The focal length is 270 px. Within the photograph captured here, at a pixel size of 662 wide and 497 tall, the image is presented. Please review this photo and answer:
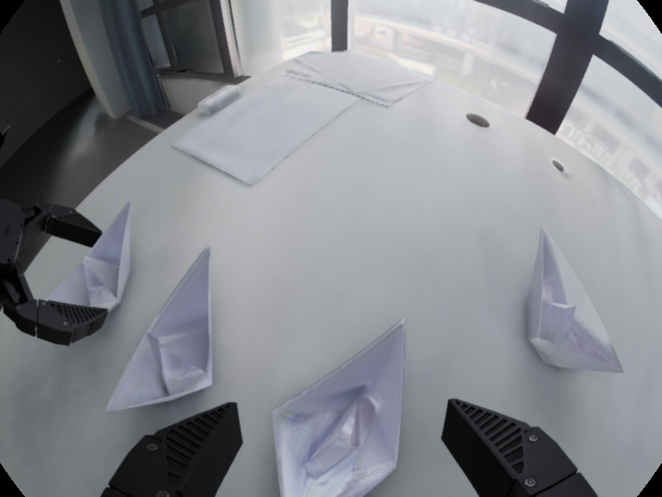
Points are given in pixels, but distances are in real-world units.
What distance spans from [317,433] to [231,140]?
408 mm

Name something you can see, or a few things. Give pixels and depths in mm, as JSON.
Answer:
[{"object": "single white paper sheet", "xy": [232, 145], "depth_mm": 381}, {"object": "pale lavender paper boat", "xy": [556, 316], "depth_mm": 191}]

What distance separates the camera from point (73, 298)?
0.204m

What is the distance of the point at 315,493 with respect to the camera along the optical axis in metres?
0.141

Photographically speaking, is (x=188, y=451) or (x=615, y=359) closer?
(x=188, y=451)

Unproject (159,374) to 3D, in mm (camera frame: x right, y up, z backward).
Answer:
(-154, -113, -192)

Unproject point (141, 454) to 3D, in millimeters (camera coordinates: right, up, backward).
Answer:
(-71, -77, -63)

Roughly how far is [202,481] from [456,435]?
114 mm

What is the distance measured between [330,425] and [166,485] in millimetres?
156

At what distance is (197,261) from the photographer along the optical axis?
0.659 ft

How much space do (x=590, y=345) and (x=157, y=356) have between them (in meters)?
0.418

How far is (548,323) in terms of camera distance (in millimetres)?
201

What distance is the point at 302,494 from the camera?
5.40 inches

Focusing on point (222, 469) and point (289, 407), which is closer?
point (222, 469)

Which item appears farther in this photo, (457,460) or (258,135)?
(258,135)

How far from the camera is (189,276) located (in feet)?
0.663

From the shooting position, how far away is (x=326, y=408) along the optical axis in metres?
0.186

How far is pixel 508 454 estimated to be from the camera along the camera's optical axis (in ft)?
0.215
